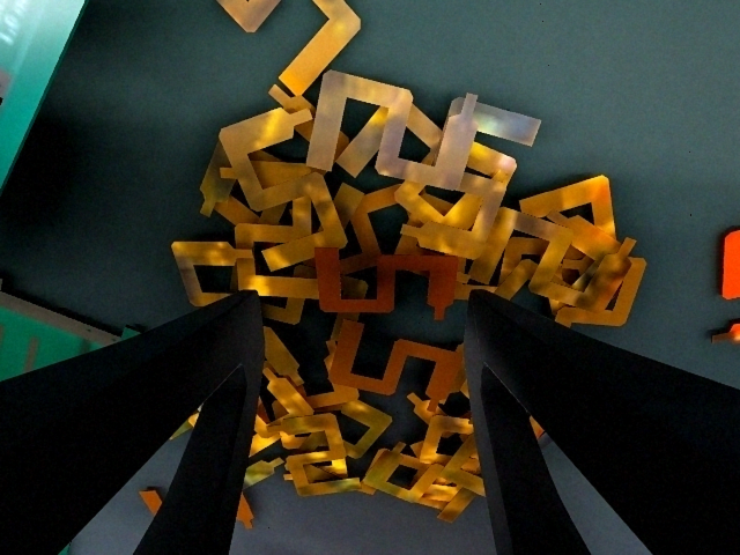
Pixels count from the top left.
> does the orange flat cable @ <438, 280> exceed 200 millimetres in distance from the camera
no
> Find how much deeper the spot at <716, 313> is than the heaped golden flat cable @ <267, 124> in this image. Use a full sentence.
In this image, the spot at <716, 313> is behind the heaped golden flat cable @ <267, 124> by roughly 23 millimetres.
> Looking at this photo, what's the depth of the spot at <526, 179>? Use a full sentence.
In this image, the depth of the spot at <526, 179> is roughly 96 millimetres.
